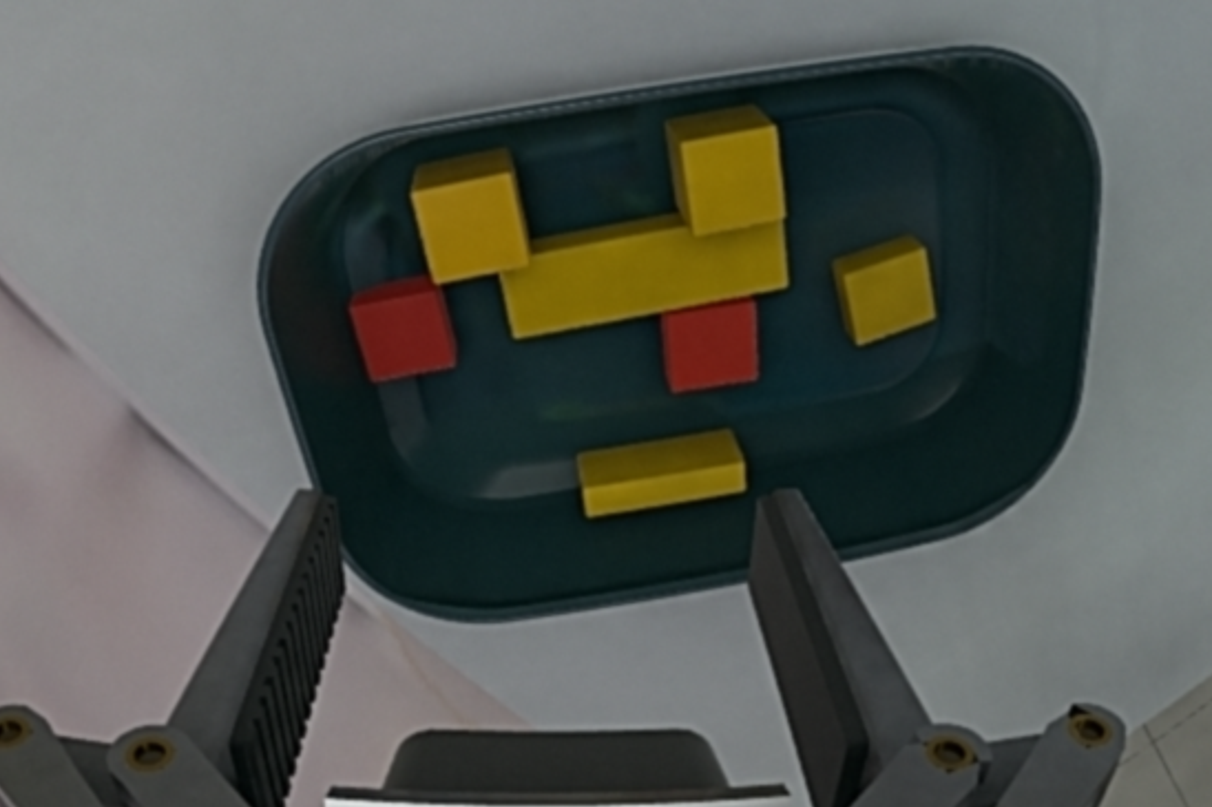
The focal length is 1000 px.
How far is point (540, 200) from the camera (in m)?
0.313
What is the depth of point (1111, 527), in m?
0.391
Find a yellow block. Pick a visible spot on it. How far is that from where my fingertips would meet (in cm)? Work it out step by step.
Where the fingertips would meet: at (546, 510), depth ≈ 18.5 cm
Yellow block: at (640, 485), depth ≈ 33.1 cm
Forward = object depth − fingertip depth = 33.1 − 18.5 = 14.6 cm
Right of the fingertips ≈ 3.2 cm
Down from the fingertips ≈ 2.9 cm
Straight-line distance = √(forward² + right² + down²) = √(14.6² + 3.2² + 2.9²) = 15.2 cm
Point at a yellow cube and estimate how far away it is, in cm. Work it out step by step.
Pixel: (452, 195)
Opposite edges: (457, 157), (482, 273)
Size in the image = √((482 − 457)² + (273 − 157)²) = 119 px
True size ≈ 3.6 cm
Distance from the camera = focal length × true size ÷ size in the image = 1000 × 3.6 ÷ 119 = 30.3 cm
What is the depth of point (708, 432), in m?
0.349
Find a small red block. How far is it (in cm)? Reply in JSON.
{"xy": [392, 317], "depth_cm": 31.1}
